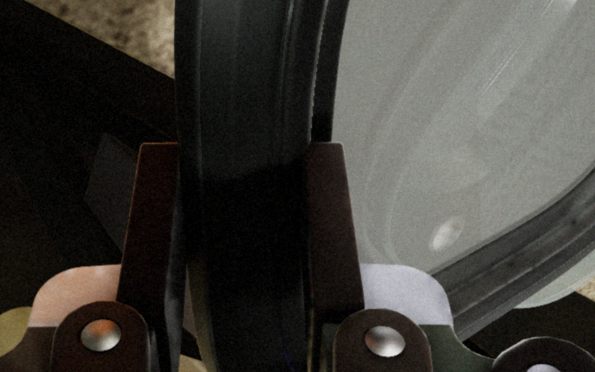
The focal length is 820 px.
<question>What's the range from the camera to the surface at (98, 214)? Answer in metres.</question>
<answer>0.428 m</answer>
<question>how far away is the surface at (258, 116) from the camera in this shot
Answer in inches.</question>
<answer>4.9 in</answer>
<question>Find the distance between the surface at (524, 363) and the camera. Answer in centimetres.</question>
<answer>10.0 cm</answer>
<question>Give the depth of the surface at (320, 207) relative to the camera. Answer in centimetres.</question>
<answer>12.4 cm</answer>
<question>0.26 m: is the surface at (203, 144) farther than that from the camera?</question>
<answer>No</answer>
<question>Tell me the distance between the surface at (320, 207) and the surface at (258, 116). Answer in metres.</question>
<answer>0.017 m</answer>
